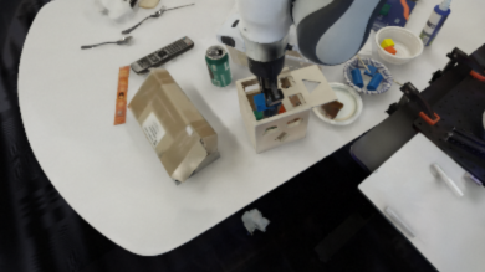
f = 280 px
Q: How wide is the brown package seen at <170, 122> from the gripper's point of view?
A: ~14.7 cm
Q: Can you estimate how long the brown package seen at <170, 122> is?
A: ~27.3 cm
Q: What is the width of the white bowl seen at <402, 39>?
A: ~14.1 cm
Q: the orange strip seen at <122, 81> vs the wooden shape sorter box seen at <265, 140>, which is further away
A: the orange strip
